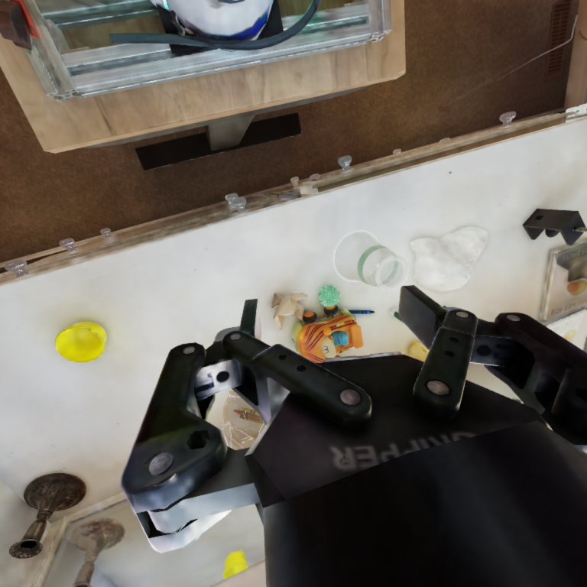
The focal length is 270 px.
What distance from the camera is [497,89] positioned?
1.34 metres

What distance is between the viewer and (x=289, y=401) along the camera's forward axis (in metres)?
0.08

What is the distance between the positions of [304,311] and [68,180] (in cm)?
112.9

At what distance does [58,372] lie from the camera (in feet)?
1.40

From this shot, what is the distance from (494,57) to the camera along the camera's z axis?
4.212ft

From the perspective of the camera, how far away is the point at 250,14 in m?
0.33

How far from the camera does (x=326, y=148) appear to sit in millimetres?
1232

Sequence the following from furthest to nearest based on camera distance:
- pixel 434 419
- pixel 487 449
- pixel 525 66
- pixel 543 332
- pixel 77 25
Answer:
1. pixel 525 66
2. pixel 77 25
3. pixel 543 332
4. pixel 434 419
5. pixel 487 449

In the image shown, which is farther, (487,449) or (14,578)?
(14,578)

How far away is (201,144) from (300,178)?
17.66 inches

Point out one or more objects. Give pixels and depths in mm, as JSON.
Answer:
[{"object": "clear cup", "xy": [362, 247], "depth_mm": 429}, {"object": "yellow cup", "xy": [75, 344], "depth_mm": 408}, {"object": "black clamp", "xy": [542, 218], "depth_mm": 539}, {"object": "tan faceted toy", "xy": [279, 318], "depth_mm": 446}, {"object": "dark candle stand", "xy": [43, 492], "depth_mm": 476}, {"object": "white crumpled sheet", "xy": [449, 255], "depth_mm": 490}]

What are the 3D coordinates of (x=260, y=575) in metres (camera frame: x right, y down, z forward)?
(-0.047, 0.400, 0.382)

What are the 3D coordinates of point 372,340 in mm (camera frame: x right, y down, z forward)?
(167, 99, 570)

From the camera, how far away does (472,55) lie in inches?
49.41

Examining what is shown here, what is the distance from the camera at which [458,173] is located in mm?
486

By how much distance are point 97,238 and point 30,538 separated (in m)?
1.00

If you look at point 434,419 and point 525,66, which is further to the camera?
point 525,66

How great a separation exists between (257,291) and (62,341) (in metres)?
0.29
